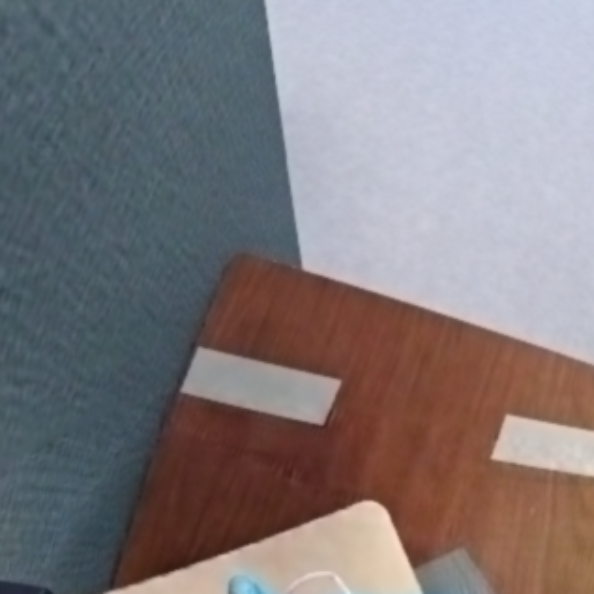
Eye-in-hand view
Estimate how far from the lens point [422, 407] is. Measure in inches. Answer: Looks like 12.2 in.
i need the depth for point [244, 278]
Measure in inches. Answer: The camera is 13.7 in from point [244, 278].
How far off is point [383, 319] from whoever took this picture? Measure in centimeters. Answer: It's roughly 33.2 cm from the lens.
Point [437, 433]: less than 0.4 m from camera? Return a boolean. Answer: True
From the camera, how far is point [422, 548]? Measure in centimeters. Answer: Its depth is about 28.1 cm.
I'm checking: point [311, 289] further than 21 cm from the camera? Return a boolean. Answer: True
